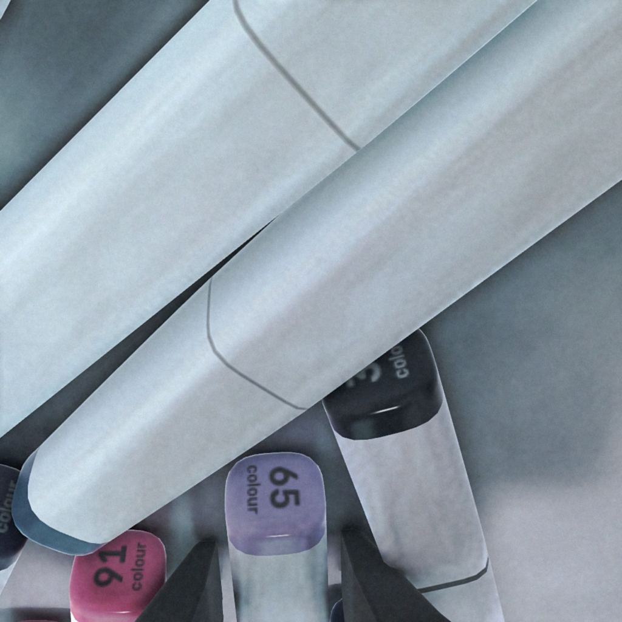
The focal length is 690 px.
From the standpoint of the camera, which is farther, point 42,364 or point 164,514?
point 164,514

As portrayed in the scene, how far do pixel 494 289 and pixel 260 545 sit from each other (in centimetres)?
4.2

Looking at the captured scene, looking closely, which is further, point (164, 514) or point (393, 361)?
point (164, 514)

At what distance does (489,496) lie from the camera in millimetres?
107

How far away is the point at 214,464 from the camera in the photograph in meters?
0.074

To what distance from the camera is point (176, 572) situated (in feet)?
0.308

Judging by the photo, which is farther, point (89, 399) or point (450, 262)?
point (89, 399)

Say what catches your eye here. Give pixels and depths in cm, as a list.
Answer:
- marker [259, 491]: 8.8 cm

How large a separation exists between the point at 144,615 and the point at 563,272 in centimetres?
6.3

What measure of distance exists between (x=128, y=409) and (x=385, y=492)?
0.101 feet

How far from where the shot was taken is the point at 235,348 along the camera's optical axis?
0.063 m

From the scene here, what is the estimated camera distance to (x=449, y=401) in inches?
3.61

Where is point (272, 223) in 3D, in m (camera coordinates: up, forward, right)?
(0.009, 0.068, -0.004)

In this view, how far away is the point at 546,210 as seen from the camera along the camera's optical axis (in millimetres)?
56

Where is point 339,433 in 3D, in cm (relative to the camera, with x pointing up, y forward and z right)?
(-1.3, 7.5, 0.3)

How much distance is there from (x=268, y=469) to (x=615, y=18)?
6.5 cm

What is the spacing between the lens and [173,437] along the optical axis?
2.76 inches

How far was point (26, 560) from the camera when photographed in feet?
0.353
